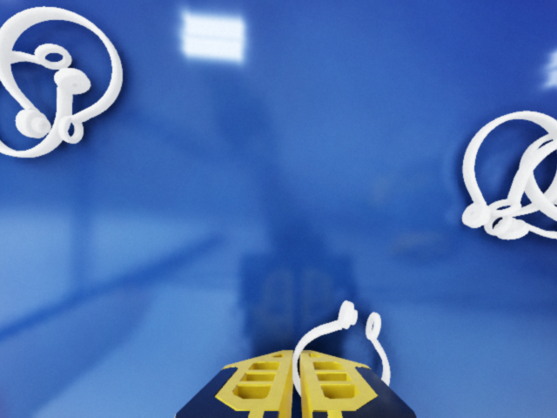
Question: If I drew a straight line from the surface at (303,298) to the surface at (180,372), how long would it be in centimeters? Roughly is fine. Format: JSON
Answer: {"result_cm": 7}

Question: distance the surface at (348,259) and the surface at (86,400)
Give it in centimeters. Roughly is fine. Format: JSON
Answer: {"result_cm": 15}

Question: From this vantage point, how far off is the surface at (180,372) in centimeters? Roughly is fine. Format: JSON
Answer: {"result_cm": 12}

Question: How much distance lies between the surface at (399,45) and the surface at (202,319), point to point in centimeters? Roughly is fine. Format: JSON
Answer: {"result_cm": 16}

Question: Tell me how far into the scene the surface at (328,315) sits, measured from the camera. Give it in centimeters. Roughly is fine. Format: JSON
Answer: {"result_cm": 11}

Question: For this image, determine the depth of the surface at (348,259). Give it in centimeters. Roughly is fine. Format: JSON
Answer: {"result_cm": 11}

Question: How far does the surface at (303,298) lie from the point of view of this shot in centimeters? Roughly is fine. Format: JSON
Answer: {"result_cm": 12}

